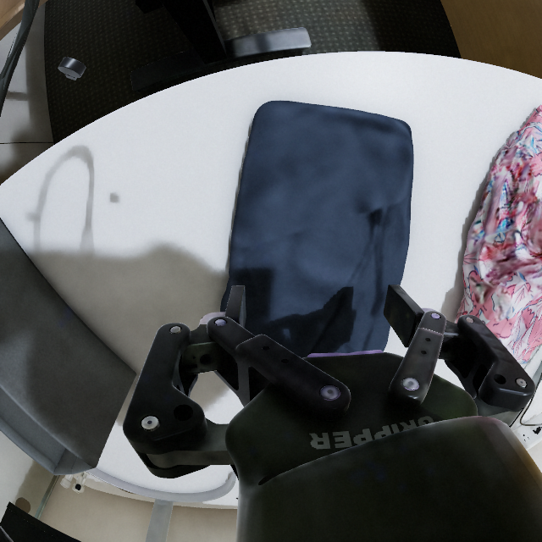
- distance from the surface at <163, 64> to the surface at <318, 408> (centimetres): 105.7
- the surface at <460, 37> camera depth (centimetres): 48.1
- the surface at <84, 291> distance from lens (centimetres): 23.8
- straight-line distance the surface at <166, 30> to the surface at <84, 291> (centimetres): 110.0
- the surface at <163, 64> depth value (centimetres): 69.5
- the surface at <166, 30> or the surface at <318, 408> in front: surface at <318, 408>
